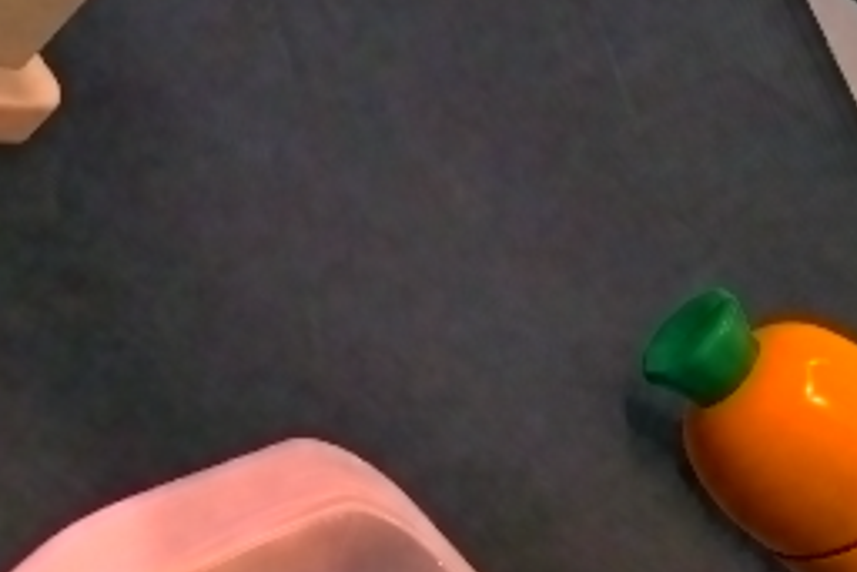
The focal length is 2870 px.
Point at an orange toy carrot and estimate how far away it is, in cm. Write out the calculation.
Location: (818, 426)
Edge pixels: (706, 491), (853, 345)
Apparent size = sqrt((853 - 706)^2 + (491 - 345)^2) = 207 px
True size: about 3.6 cm
Distance from the camera = focal length * true size / apparent size = 2870 * 3.6 / 207 = 49.9 cm
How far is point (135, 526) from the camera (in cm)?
34.7
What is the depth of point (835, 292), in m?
0.635
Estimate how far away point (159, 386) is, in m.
0.401
